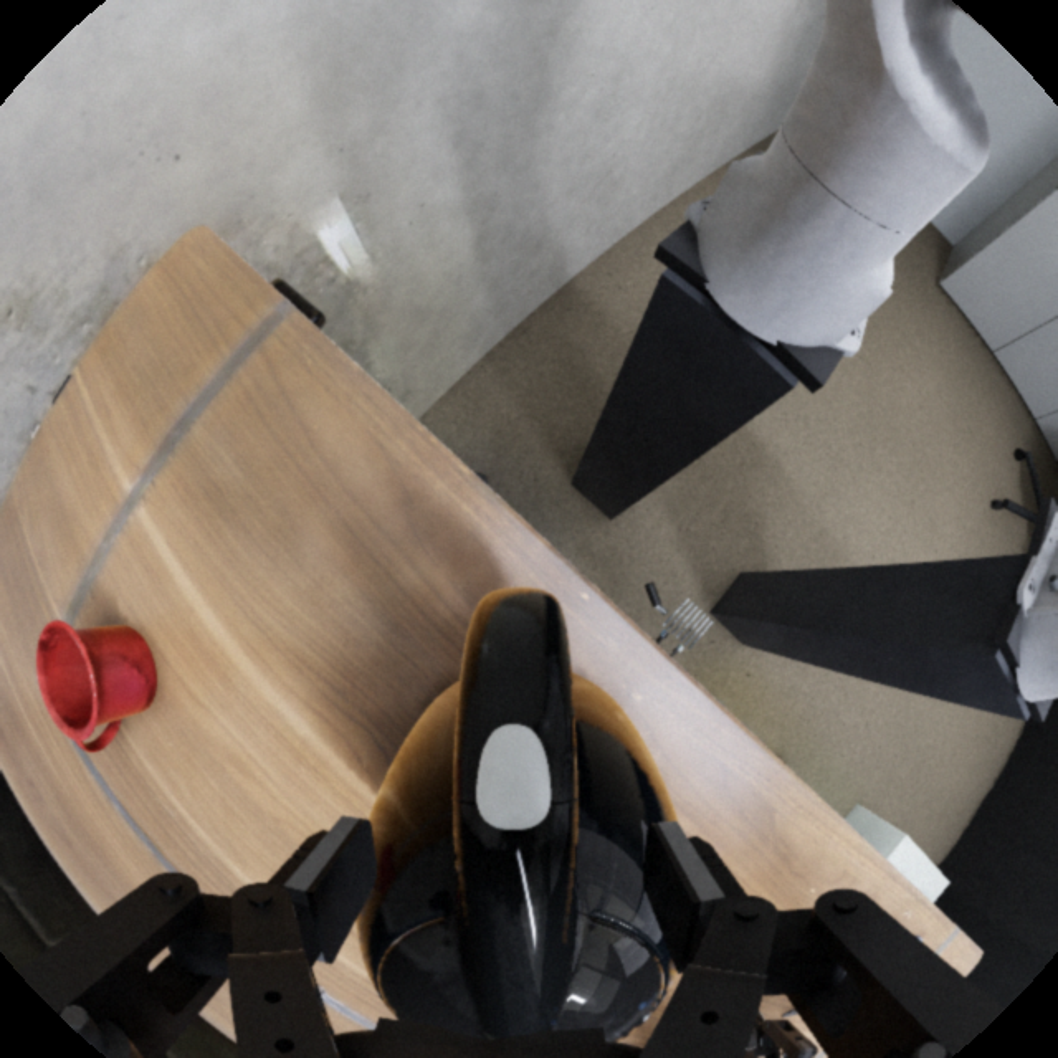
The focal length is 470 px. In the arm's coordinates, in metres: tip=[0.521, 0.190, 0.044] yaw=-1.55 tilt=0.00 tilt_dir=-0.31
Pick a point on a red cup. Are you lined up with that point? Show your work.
Red cup: pixel (113, 665)
Spot straight below the gripper: (510, 825)
Gap right in the picture ≈ -0.306 m
Gap up in the picture ≈ -0.004 m
Picture right, in the arm's axes = (cos(yaw), sin(yaw)) = (cos(-1.55), sin(-1.55)) = (0.021, -1.000)
Picture up, in the arm's axes = (-sin(yaw), cos(yaw)) = (1.000, 0.021)
Move = gap right · picture right + gap up · picture up = -0.306 · (0.021, -1.000) + (-0.004) · (1.000, 0.021) = (-0.010, 0.306) m
New position = tip + move = (0.521, 0.190) + (-0.010, 0.306) = (0.511, 0.496) m
Length of the move = √((-0.010)² + 0.306²) = 0.306 m
Lined up (within 0.02 m)? 0.306 ≥ 0.02, so no
